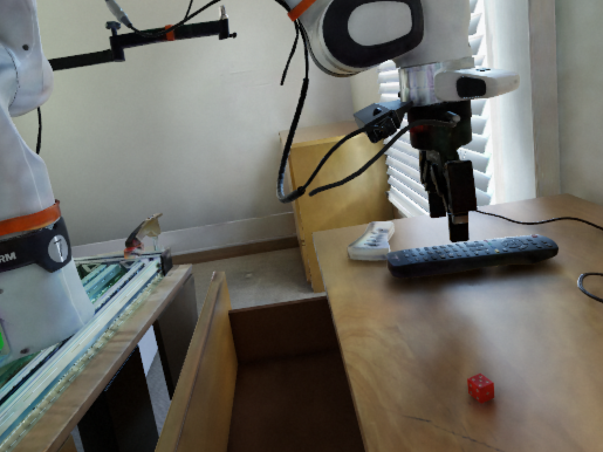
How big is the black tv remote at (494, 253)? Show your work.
True size ≈ 21.6 cm
Endpoints: (386, 265), (558, 246)
Size in the image = √((558 - 386)² + (265 - 246)²) = 173 px
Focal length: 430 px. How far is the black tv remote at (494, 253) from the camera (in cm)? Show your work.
Depth = focal length · true size / size in the image = 430 · 21.6 / 173 = 53.7 cm
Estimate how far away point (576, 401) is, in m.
0.333
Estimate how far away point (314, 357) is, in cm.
78.2
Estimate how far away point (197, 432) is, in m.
0.484
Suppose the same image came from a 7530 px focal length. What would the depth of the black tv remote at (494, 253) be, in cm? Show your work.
Depth = focal length · true size / size in the image = 7530 · 21.6 / 173 = 940.2 cm
